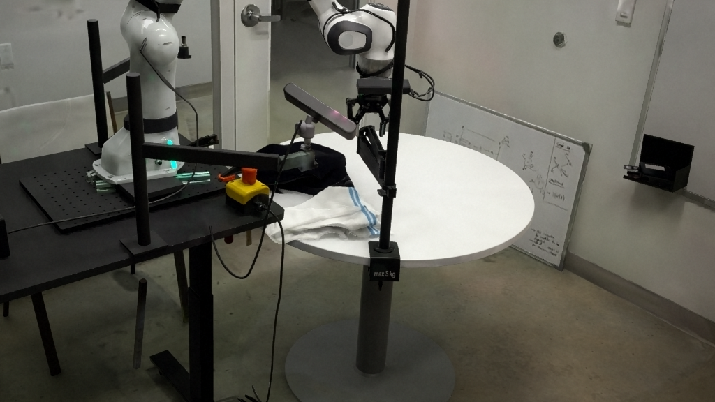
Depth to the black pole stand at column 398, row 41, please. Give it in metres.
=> 1.76
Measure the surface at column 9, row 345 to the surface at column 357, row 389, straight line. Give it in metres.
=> 1.21
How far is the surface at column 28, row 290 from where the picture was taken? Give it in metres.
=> 1.54
